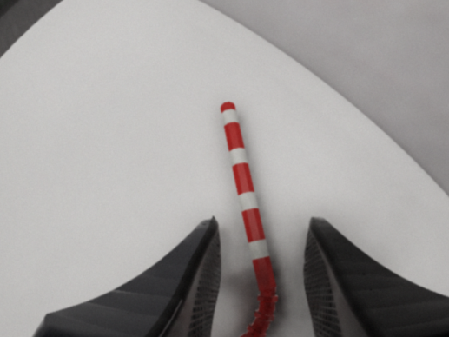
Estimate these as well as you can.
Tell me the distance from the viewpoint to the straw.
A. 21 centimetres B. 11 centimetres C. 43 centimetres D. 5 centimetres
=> B
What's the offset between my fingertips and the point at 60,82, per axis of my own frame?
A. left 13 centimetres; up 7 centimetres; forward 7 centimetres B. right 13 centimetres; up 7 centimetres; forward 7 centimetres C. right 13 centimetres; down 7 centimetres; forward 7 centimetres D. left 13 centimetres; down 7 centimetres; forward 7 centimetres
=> A
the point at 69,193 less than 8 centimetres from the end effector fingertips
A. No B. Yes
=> A
